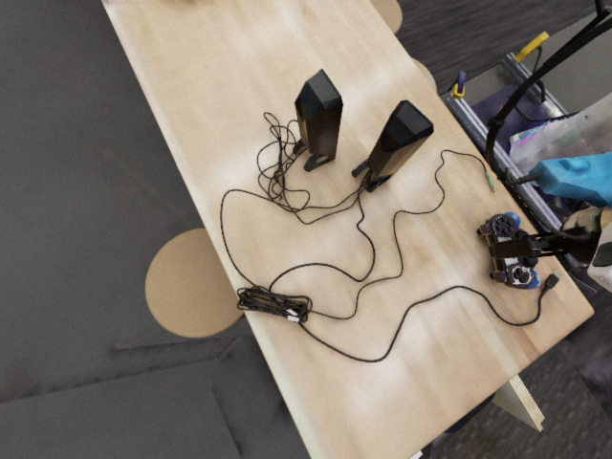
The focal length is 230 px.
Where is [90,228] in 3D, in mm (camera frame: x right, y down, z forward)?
(-1271, -10, 1382)

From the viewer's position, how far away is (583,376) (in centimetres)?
129.6

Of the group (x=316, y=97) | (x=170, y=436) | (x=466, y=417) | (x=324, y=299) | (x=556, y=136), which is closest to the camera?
(x=316, y=97)

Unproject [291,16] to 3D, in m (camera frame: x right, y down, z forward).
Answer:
(-0.033, -0.518, 0.549)

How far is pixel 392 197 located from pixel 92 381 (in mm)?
1714

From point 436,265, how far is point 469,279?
0.231ft

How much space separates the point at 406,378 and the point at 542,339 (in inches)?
10.89

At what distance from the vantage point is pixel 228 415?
1.20 m

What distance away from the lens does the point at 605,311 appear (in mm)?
1386

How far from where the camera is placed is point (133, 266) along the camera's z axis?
1.34 m

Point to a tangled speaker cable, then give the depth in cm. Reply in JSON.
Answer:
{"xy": [255, 304], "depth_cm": 37.6}

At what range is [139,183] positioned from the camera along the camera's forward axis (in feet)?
4.77

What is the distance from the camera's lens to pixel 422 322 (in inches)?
15.93

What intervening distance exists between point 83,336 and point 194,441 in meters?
0.81

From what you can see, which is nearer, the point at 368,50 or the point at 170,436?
the point at 368,50

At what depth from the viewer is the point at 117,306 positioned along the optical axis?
129.2 cm

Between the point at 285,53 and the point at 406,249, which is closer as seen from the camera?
the point at 406,249

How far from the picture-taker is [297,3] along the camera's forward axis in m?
0.56
